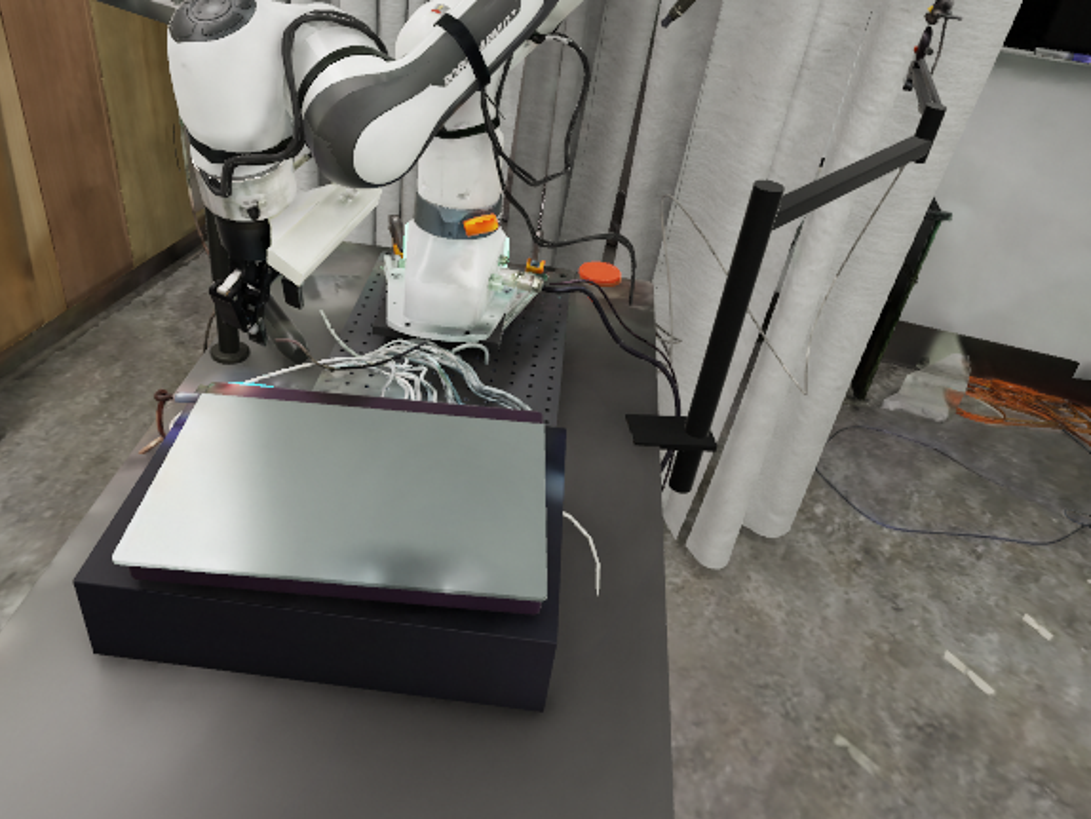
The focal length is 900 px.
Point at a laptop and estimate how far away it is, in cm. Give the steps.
Position in the image: (479, 546)
Opposite edges: (156, 478), (545, 512)
Size in the image = sqrt((545 - 156)^2 + (512 - 478)^2) = 390 px
Actual size ≈ 33.8 cm
Depth = focal length * actual size / size in the image = 900 * 33.8 / 390 = 78.0 cm
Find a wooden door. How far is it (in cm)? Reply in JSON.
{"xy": [84, 234], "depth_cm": 258.4}
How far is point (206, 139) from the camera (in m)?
0.76
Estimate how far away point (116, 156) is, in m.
2.62
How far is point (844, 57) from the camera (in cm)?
159.1
